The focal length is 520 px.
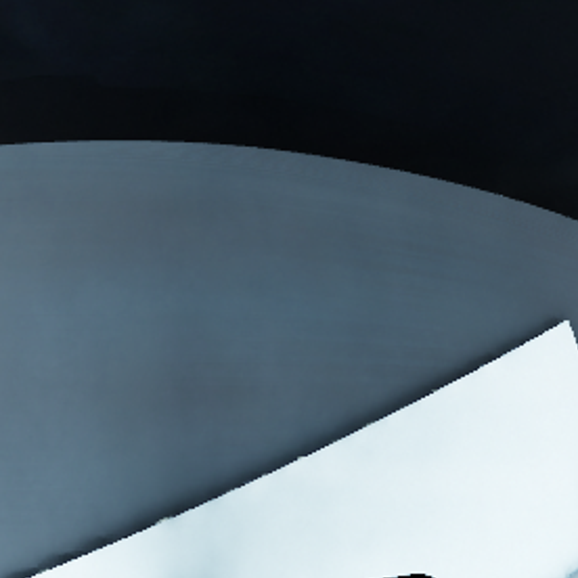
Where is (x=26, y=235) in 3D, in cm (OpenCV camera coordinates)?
(-10.1, -2.5, 18.8)

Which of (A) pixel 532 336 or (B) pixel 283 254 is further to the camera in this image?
(A) pixel 532 336

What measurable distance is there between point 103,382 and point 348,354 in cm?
9.6

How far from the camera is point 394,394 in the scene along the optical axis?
0.678ft

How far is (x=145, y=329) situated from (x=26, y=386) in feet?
0.164

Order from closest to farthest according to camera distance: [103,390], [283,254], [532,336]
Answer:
[103,390] → [283,254] → [532,336]

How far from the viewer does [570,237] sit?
0.261m

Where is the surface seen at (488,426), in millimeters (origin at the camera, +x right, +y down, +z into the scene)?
(88, 53, 208)

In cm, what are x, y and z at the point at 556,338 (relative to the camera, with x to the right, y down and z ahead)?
(13.0, 1.6, 23.1)

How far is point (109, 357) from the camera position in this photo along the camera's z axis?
0.182 metres

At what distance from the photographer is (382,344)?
211 millimetres

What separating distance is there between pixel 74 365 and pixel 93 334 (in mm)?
14

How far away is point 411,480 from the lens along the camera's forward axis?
19.2cm

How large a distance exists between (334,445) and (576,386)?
13.3 centimetres

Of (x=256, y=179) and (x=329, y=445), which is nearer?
(x=329, y=445)

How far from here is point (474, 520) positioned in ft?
0.640

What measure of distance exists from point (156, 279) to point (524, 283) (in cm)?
17.3

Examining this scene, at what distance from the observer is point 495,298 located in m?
0.234

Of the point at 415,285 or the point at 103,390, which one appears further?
the point at 415,285

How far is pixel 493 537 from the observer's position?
7.70 inches

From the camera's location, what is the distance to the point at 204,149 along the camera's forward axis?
0.217 metres

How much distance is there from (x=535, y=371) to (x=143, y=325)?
173 millimetres

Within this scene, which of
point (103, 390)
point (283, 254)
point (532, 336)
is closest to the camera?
point (103, 390)
